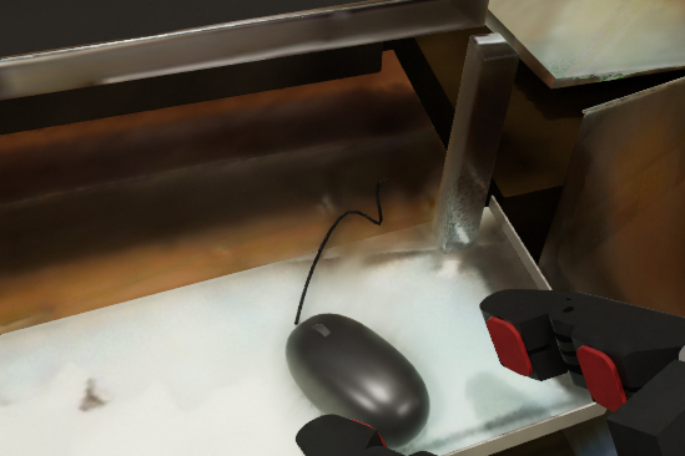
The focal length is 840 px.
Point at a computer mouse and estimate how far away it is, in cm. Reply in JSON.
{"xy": [330, 354], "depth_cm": 50.8}
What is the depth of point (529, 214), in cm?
71.6
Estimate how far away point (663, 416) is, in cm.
28.6
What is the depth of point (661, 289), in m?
0.584
